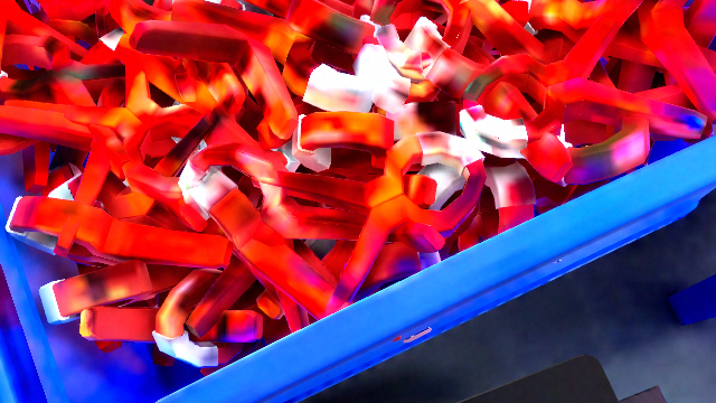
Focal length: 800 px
Measured in 3D, the distance from pixel (84, 53) to the red spring clamp located at (605, 106) is 21cm.
The photo places pixel (373, 298) at a depth of 25cm.
The distance between the lens and the red spring clamp located at (605, 106) is 28cm.
The camera sees pixel (573, 197) at a depth of 35cm.
